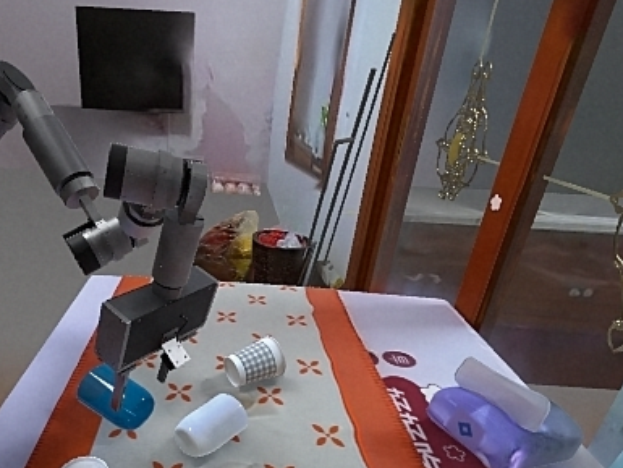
Operator: what depth is the white plastic cup at 194,439 at
[cm]
Robot: 54.9 cm, roughly.
Operator: Depth estimate for the purple tissue pack at 544,434, please. [cm]
Robot: The purple tissue pack at 544,434 sits about 69.1 cm away.
Operator: Taking 40 cm as the threshold, is the grey checked paper cup at 248,365 beyond it from the camera? Answer yes or no.
Robot: Yes.
Operator: Is the spot at 169,300 nearer to the camera than the spot at 541,452, or the other way round?
Robot: Pretty sure it's the spot at 169,300.
